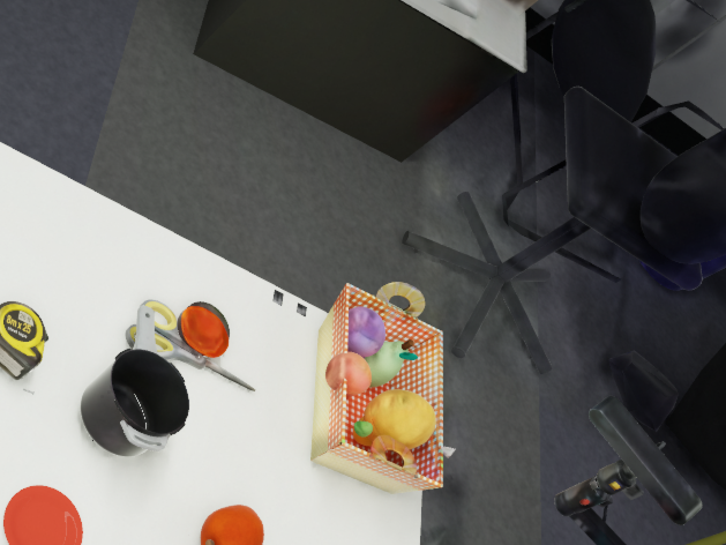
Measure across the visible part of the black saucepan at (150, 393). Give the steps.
Real size ≈ 11.8 cm
Endpoints: (107, 366), (186, 417)
Apparent size = √((186 - 107)² + (417 - 366)²) = 94 px
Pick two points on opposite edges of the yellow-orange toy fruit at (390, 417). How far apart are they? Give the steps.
Real size ≈ 10.2 cm
Endpoints: (363, 415), (436, 421)
Apparent size = √((436 - 363)² + (421 - 415)²) = 73 px
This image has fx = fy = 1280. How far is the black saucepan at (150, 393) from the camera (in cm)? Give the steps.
Depth = focal length × real size / apparent size = 1280 × 11.8 / 94 = 160.7 cm
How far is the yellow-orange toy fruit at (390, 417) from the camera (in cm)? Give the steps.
Depth = focal length × real size / apparent size = 1280 × 10.2 / 73 = 178.8 cm
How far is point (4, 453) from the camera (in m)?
1.468
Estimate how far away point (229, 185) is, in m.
3.090
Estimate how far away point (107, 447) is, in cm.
152.9
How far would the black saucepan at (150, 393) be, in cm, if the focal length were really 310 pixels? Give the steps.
Depth = focal length × real size / apparent size = 310 × 11.8 / 94 = 38.9 cm
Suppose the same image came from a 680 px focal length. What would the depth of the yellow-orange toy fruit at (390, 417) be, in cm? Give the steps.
Depth = focal length × real size / apparent size = 680 × 10.2 / 73 = 95.0 cm
